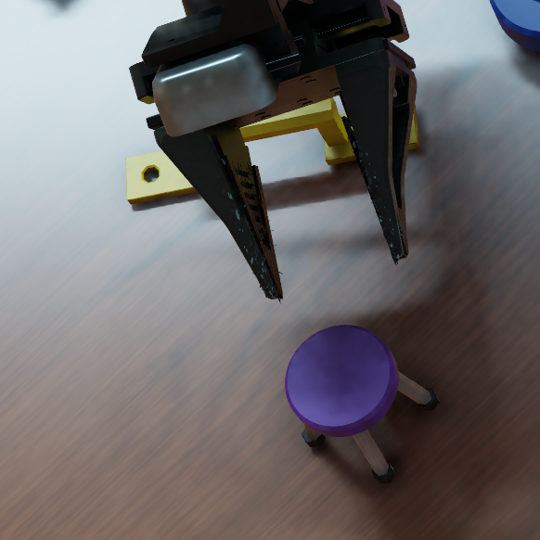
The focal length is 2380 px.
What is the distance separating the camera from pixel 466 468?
0.985 metres

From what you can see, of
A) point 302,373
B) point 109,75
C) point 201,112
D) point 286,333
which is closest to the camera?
point 201,112

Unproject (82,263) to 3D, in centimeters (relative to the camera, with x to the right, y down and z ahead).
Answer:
(-8.5, -0.3, 108.2)

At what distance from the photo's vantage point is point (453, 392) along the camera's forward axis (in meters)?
1.001

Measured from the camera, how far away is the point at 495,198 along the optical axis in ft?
3.384

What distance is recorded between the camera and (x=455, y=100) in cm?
105.7

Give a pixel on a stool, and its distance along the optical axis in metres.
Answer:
(318,383), 0.963 metres

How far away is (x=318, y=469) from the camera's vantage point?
39.59 inches

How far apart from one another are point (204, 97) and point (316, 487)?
0.218 meters

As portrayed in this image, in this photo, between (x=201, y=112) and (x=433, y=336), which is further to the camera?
(x=433, y=336)

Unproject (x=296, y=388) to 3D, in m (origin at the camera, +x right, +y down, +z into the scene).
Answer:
(0.011, 0.048, 0.965)

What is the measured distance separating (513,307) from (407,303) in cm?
4.7

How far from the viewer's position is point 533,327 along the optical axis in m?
1.002

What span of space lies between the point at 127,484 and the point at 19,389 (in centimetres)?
7.4

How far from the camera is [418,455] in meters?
0.994

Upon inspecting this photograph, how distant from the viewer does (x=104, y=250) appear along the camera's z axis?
1081 mm

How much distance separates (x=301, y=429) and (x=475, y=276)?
3.89 inches

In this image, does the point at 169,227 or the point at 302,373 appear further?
the point at 169,227
